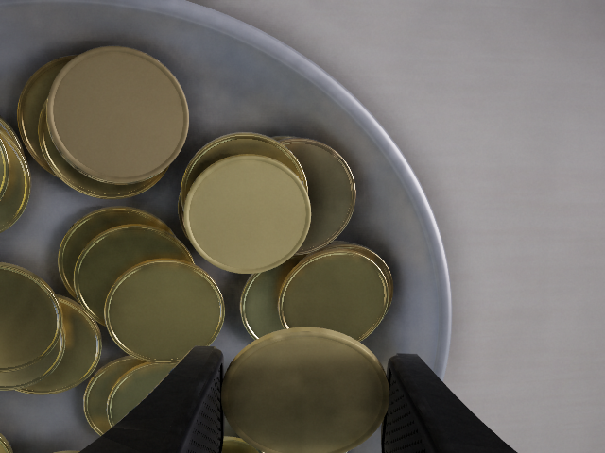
**Lateral shift needed to align the end effector with the dull brownish-gold coin near 122,124 (cm)? No need to be exact. Write numbers in words.**
left: five centimetres

**Tell me the along-axis distance from the gripper's tips to the dull brownish-gold coin near 122,124. Answer in cm. No need to be exact. Write numbers in words.**
four centimetres

